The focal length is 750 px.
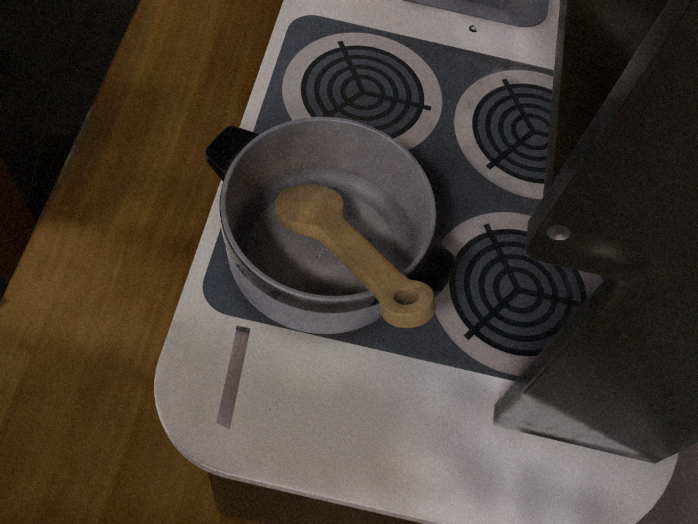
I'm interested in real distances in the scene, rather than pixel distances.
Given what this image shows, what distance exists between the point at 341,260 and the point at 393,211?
8.2 cm

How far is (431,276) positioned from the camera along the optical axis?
1.357ft

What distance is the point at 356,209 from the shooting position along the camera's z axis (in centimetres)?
49.3

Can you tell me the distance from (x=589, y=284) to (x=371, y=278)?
17.4 cm

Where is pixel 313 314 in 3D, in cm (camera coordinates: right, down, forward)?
(-2.0, 2.9, 41.4)

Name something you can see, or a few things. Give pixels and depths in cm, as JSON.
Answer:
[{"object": "wooden spoon", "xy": [304, 211], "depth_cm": 45.6}]

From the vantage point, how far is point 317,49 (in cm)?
55.9

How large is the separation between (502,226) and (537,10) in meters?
0.210

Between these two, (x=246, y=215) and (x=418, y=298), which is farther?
(x=246, y=215)

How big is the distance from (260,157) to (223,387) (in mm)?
140

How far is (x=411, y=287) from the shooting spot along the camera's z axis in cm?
38.4

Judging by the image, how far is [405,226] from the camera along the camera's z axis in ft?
1.587

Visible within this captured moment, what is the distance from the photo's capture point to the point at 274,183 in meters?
0.489

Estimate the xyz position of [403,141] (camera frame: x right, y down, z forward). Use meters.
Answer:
(0.038, -0.085, 0.527)

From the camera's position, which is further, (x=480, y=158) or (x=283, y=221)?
(x=480, y=158)

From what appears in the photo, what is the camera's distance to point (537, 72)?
572 millimetres

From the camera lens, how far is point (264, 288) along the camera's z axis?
40.7 centimetres

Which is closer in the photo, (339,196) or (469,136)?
(339,196)
